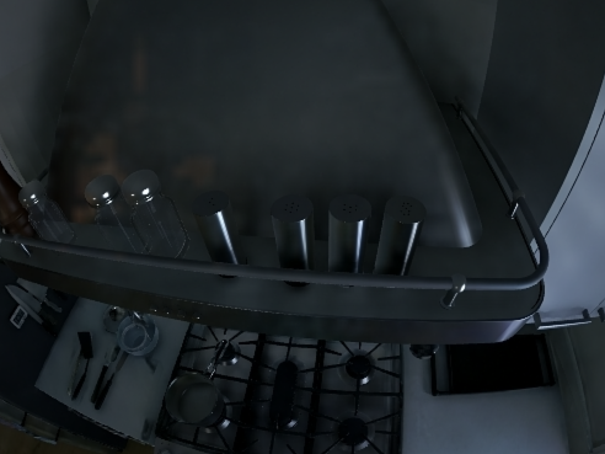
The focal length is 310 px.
* **more distant of the steel shaker near (294, 246) / the spot at (485, 257):** The spot at (485, 257).
* **closest to lens, the spot at (562, 251) or the steel spice canister near (394, 231):** The steel spice canister near (394, 231).
* **range to the spot at (41, 131):** 18 in.
* **estimated 3D distance, the spot at (485, 257) to the steel shaker near (294, 246):** 8 in.
* **the spot at (387, 277) observed depth:** 9 in.
* **the spot at (154, 143) depth value:** 12 in.
* **dist the spot at (154, 143) to the steel spice canister near (394, 231):** 10 in.
